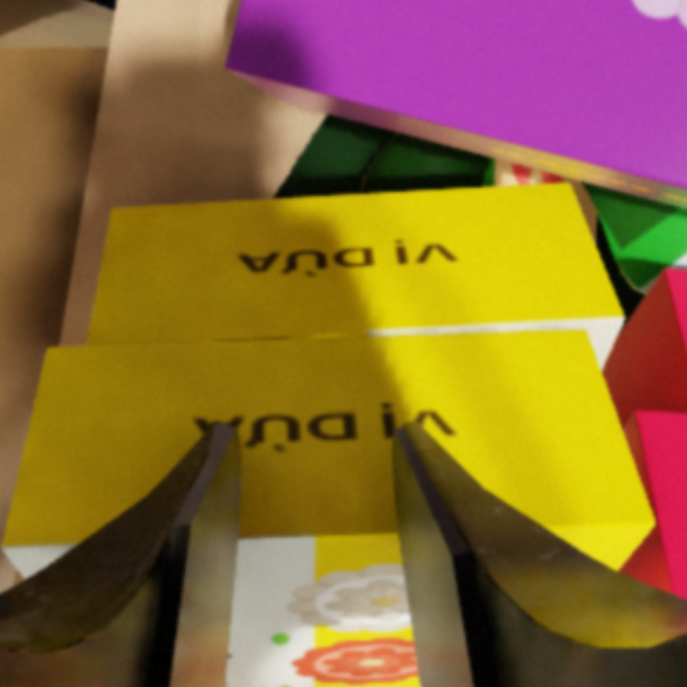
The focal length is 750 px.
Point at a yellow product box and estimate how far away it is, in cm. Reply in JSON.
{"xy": [253, 270], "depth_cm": 20.1}
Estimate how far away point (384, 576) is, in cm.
17.0
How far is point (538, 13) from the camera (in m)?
0.153
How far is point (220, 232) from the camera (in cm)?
21.1
